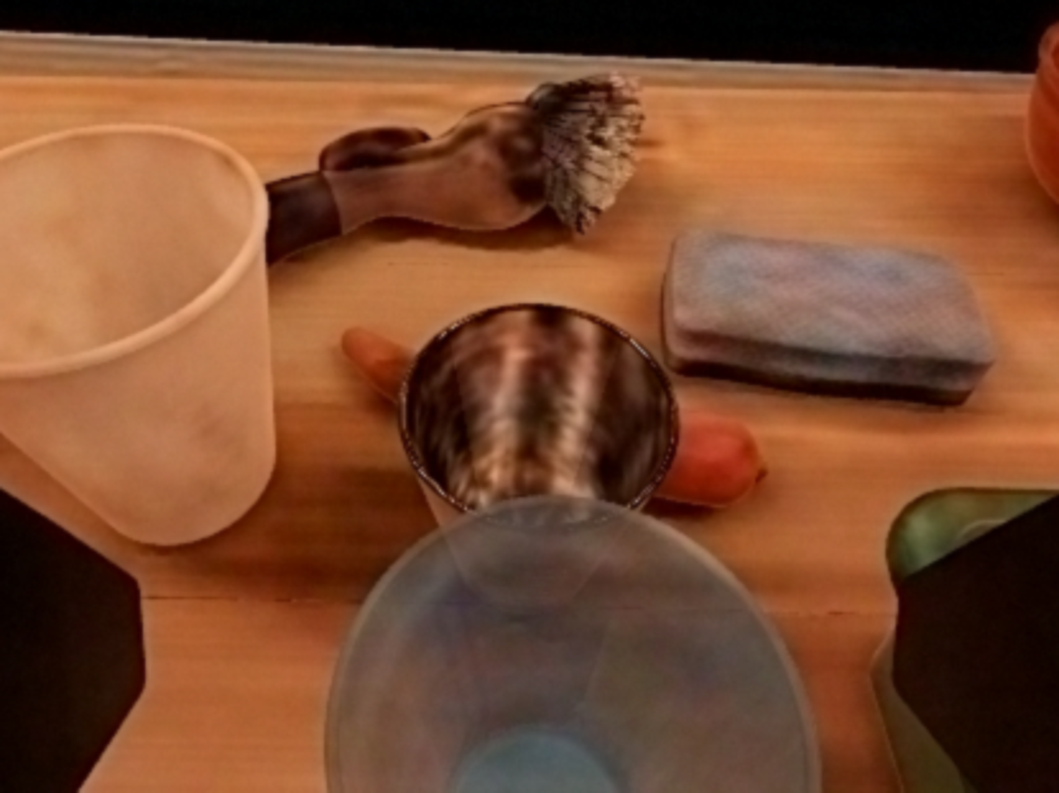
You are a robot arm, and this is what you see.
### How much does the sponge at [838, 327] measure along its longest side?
11.6 cm.

